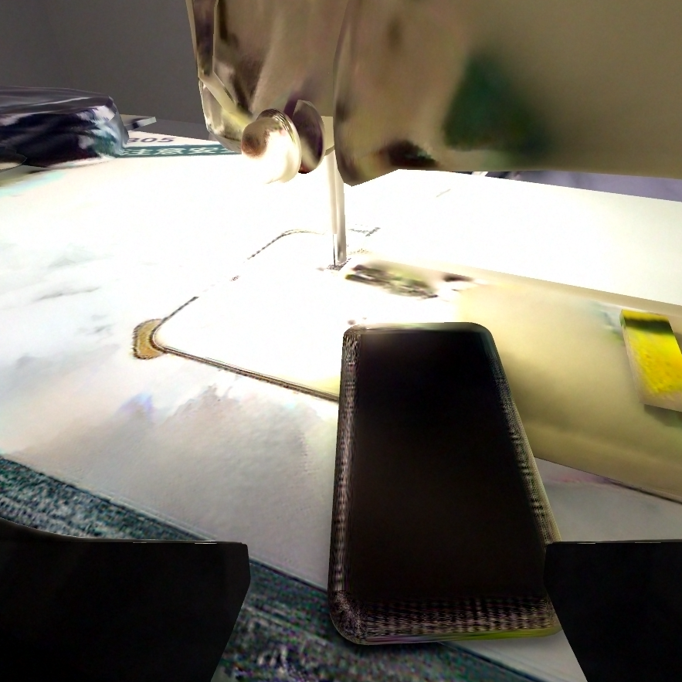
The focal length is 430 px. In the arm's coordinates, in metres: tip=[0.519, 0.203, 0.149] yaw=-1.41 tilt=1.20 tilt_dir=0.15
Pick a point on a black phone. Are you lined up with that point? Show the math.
Black phone: at (414, 575)
Spot straight below the gripper: (390, 646)
Offset right in the image ≈ 0.009 m
Offset up in the image ≈ 0.017 m
Image right, in the arm's axes = (cos(yaw), sin(yaw)) = (cos(-1.41), sin(-1.41)) = (0.160, -0.987)
Image up, in the arm's axes = (-sin(yaw), cos(yaw)) = (0.987, 0.160)
Move = offset right * image right + offset up * image up = 0.009 * (0.160, -0.987) + 0.017 * (0.987, 0.160) = (0.018, -0.006) m
New position = tip + move = (0.519, 0.203) + (0.018, -0.006) = (0.537, 0.197) m
Distance to move = sqrt(0.018^2 + (-0.006)^2) = 0.019 m
Lined up (within 0.02 m)? 0.019 < 0.02, so yes
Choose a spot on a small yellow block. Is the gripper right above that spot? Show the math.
Small yellow block: at (659, 374)
Spot straight below the gripper: (390, 646)
Offset right in the image ≈ 0.150 m
Offset up in the image ≈ 0.126 m
Image right, in the arm's axes = (cos(yaw), sin(yaw)) = (cos(-1.41), sin(-1.41)) = (0.160, -0.987)
Image up, in the arm's axes = (-sin(yaw), cos(yaw)) = (0.987, 0.160)
Move = offset right * image right + offset up * image up = 0.150 * (0.160, -0.987) + 0.126 * (0.987, 0.160) = (0.148, -0.128) m
New position = tip + move = (0.519, 0.203) + (0.148, -0.128) = (0.667, 0.075) m
Distance to move = sqrt(0.148^2 + (-0.128)^2) = 0.196 m
Lined up (within 0.02 m)? 0.196 >= 0.02, so no
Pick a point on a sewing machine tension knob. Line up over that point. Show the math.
Sewing machine tension knob: at (272, 134)
Spot straight below the gripper: (390, 646)
Offset right in the image ≈ -0.051 m
Offset up in the image ≈ 0.131 m
Image right, in the arm's axes = (cos(yaw), sin(yaw)) = (cos(-1.41), sin(-1.41)) = (0.160, -0.987)
Image up, in the arm's axes = (-sin(yaw), cos(yaw)) = (0.987, 0.160)
Move = offset right * image right + offset up * image up = -0.051 * (0.160, -0.987) + 0.131 * (0.987, 0.160) = (0.121, 0.071) m
New position = tip + move = (0.519, 0.203) + (0.121, 0.071) = (0.640, 0.274) m
Distance to move = sqrt(0.121^2 + 0.071^2) = 0.140 m
Lined up already (within 0.02 m)? 0.140 >= 0.02, so no
